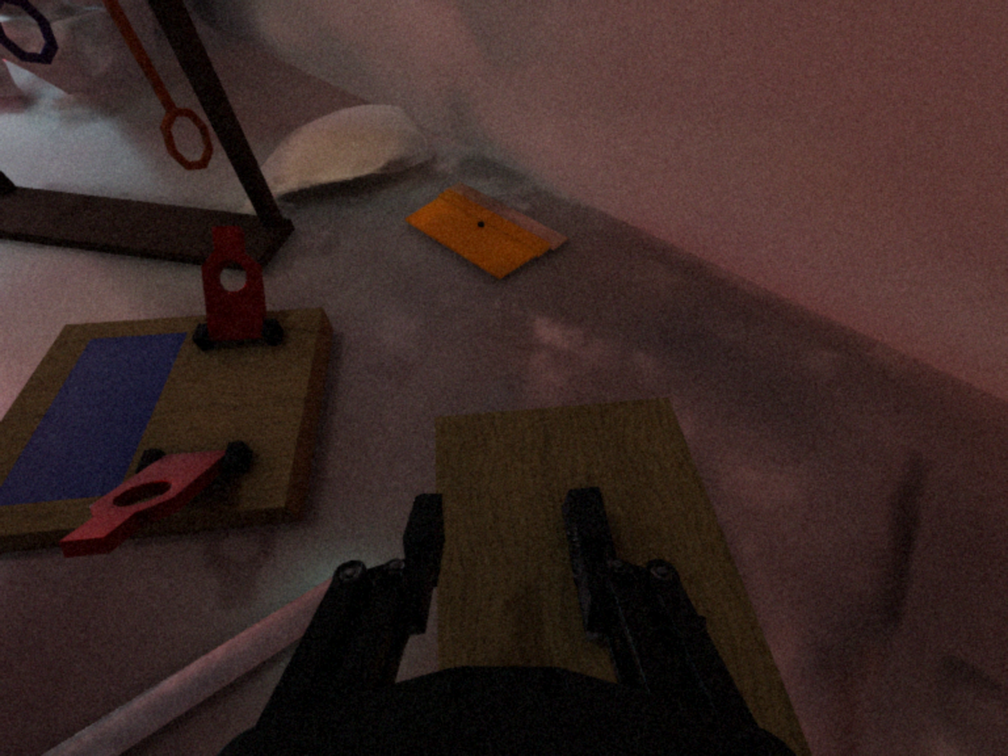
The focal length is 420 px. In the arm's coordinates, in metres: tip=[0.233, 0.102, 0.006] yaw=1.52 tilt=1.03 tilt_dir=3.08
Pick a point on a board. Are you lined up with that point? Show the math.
Board: at (139, 403)
Spot straight below the gripper: (502, 576)
Offset right in the picture ≈ -0.297 m
Offset up in the picture ≈ 0.146 m
Picture right, in the arm's axes = (cos(yaw), sin(yaw)) = (cos(1.52), sin(1.52)) = (0.051, 0.999)
Picture up, in the arm's axes = (-sin(yaw), cos(yaw)) = (-0.999, 0.051)
Move = offset right × picture right + offset up × picture up = -0.297 × (0.051, 0.999) + 0.146 × (-0.999, 0.051) = (-0.161, -0.289) m
New position = tip + move = (0.233, 0.102) + (-0.161, -0.289) = (0.072, -0.187) m
Length of the move = √((-0.161)² + (-0.289)²) = 0.331 m
Lined up (within 0.02 m)? 0.331 ≥ 0.02, so no
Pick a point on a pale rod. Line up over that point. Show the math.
Pale rod: at (110, 740)
Spot straight below the gripper: (502, 576)
Offset right in the picture ≈ -0.215 m
Offset up in the picture ≈ -0.065 m
Picture right, in the arm's axes = (cos(yaw), sin(yaw)) = (cos(1.52), sin(1.52)) = (0.051, 0.999)
Picture up, in the arm's axes = (-sin(yaw), cos(yaw)) = (-0.999, 0.051)
Move = offset right × picture right + offset up × picture up = -0.215 × (0.051, 0.999) + (-0.065) × (-0.999, 0.051) = (0.054, -0.218) m
New position = tip + move = (0.233, 0.102) + (0.054, -0.218) = (0.287, -0.116) m
Length of the move = √(0.054² + (-0.218)²) = 0.225 m
Already lined up (within 0.02 m)? 0.225 ≥ 0.02, so no
